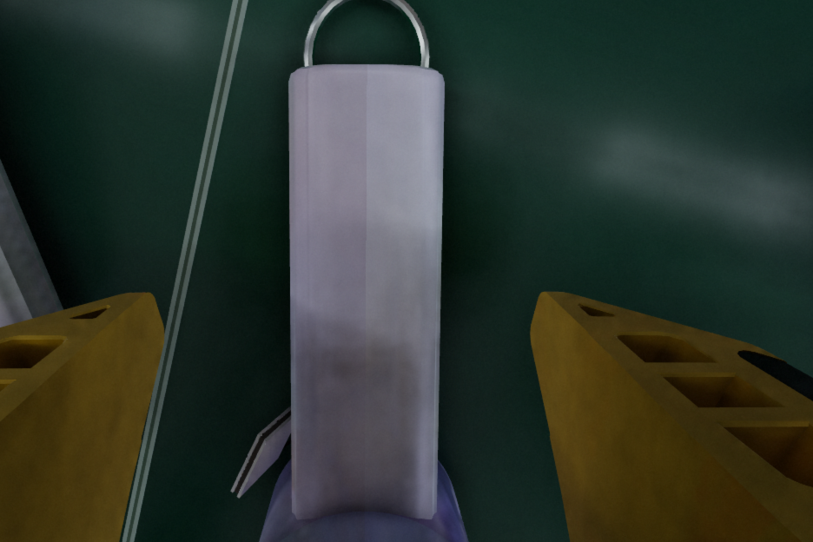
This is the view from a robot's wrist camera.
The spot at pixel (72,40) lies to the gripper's left.
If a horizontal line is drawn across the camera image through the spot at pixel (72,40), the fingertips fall below it.
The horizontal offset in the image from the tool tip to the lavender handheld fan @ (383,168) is 0.3 inches to the right.
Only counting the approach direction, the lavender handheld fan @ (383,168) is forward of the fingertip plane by 1.0 inches.
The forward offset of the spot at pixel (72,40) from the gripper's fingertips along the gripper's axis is 2.5 inches.
